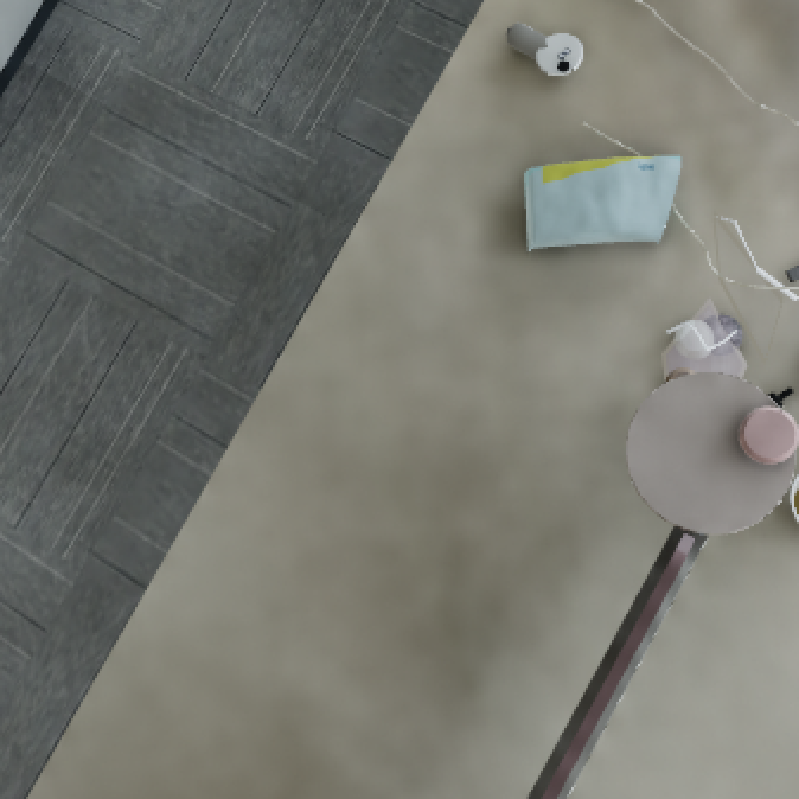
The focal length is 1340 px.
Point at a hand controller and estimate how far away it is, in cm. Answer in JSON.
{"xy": [555, 46], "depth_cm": 187.5}
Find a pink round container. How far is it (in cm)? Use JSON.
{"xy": [778, 427], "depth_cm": 155.7}
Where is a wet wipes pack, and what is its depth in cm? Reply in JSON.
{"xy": [551, 190], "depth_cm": 180.6}
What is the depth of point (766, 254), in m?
1.777
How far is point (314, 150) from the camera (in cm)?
278.0
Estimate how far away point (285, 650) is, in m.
1.817
